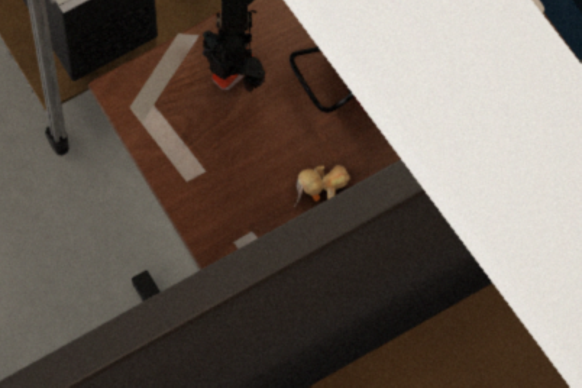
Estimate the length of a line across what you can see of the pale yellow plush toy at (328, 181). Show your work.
True span ≈ 7.3 cm
Edge pixels: (297, 188), (350, 177)
Span in the image = √((350 - 297)² + (188 - 177)²) = 54 px
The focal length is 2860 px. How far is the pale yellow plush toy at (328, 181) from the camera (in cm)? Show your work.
Depth = focal length × true span / span in the image = 2860 × 7.3 / 54 = 386.6 cm
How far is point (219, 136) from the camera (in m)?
3.899
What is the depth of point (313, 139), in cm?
389.6
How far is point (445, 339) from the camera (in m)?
3.864
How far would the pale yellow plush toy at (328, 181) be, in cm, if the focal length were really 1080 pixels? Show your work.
Depth = focal length × true span / span in the image = 1080 × 7.3 / 54 = 146.0 cm
